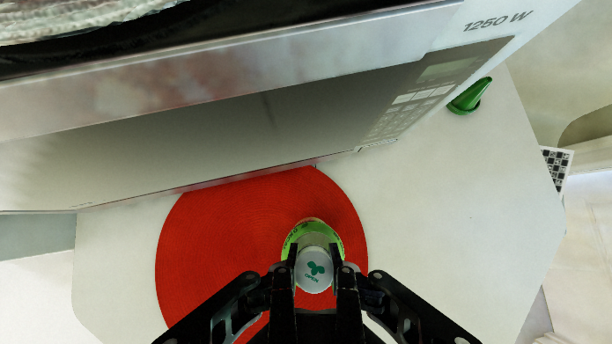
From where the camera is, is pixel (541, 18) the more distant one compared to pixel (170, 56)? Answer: yes
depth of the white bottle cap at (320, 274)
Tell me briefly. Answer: About 14.5 centimetres from the camera.
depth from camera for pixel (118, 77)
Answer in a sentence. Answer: The camera is 9.3 centimetres from pixel (118, 77).
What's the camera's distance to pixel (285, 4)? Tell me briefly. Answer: Roughly 8.9 centimetres from the viewpoint.
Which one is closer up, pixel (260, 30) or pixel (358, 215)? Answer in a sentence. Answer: It looks like pixel (260, 30) is nearer.
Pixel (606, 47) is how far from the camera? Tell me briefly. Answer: 44.6 centimetres or so.
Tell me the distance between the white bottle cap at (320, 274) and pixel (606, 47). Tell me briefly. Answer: Around 84.6 centimetres, point to point.
